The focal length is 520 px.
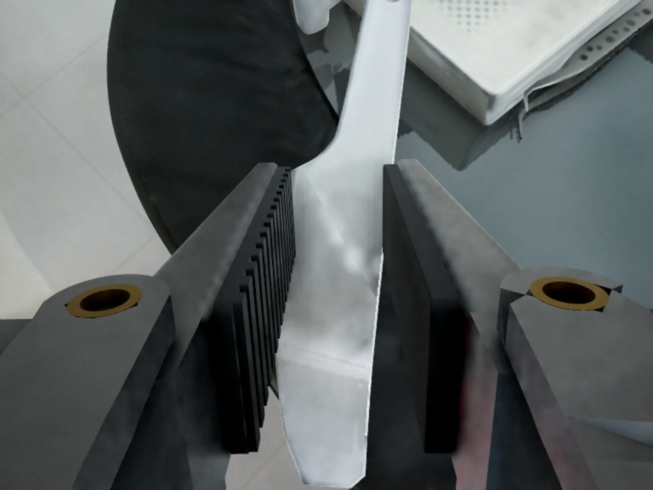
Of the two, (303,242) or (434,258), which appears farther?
(303,242)

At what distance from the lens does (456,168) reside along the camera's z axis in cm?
21.9

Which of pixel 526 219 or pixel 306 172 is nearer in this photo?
pixel 306 172

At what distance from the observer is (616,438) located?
28 millimetres

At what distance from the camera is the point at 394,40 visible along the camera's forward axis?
0.136 meters

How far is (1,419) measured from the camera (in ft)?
0.100

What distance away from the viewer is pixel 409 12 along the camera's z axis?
13.8 cm

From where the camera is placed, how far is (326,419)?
10.7cm

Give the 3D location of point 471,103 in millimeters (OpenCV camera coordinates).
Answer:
(59, -58, 215)

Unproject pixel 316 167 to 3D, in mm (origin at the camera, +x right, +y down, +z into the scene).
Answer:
(-2, -19, 125)

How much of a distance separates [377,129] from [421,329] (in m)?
0.077

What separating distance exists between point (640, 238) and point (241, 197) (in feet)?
0.598

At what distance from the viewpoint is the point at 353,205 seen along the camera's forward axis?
0.399 ft

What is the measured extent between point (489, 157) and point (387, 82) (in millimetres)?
104

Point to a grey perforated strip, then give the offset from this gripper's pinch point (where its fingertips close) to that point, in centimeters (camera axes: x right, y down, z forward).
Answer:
(589, 59), offset (10.8, -7.1, 10.7)

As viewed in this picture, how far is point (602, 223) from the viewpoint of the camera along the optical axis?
209 mm

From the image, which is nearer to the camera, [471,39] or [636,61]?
[471,39]
